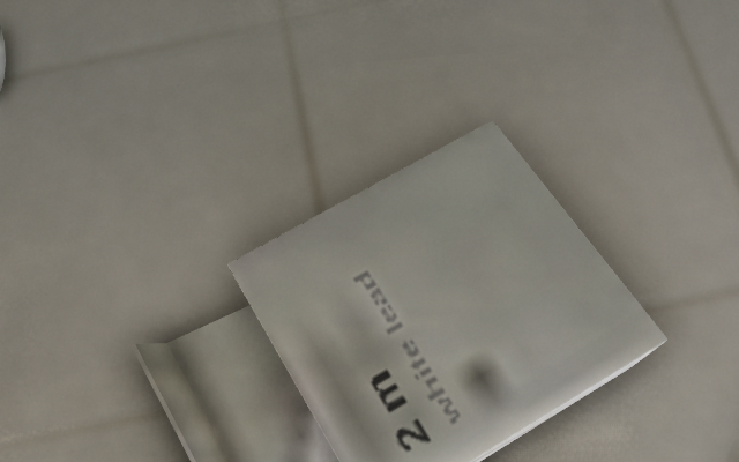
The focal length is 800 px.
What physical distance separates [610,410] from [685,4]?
127mm

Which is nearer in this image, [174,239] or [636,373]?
[636,373]

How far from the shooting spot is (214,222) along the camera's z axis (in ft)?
0.754

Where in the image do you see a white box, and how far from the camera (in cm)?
[439,338], 17.7 cm

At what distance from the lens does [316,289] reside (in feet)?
0.600

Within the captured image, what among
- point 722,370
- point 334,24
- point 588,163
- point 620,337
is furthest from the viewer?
point 334,24

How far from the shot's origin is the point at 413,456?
0.169m

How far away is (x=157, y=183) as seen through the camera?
0.773 feet

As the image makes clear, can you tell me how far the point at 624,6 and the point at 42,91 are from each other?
18.2 centimetres

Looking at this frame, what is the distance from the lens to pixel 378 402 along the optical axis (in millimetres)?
173

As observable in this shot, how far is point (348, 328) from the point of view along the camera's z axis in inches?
7.06

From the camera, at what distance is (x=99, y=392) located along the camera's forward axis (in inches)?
8.43

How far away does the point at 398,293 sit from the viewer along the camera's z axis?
7.15 inches

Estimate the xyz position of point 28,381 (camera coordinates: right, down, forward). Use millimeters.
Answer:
(-92, 41, 217)

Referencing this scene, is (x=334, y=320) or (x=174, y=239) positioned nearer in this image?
(x=334, y=320)

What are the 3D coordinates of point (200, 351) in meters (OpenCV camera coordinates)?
(-0.044, 0.031, 0.208)

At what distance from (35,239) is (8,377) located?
40mm

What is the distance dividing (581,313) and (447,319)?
0.097 feet
